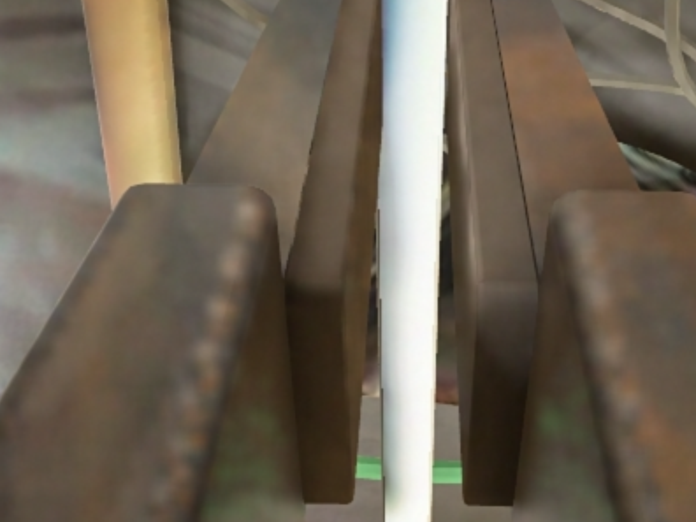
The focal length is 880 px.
What is the distance between the spot at [266, 41] and the white rod at [413, 13], measured point to point?
Answer:
2.6 cm
Between the spot at [408, 225] and the spot at [408, 109], how far is it?
Answer:
1.6 cm
If I'm looking through this camera, how far away is the white rod at [413, 13]?
Answer:
8.7 cm
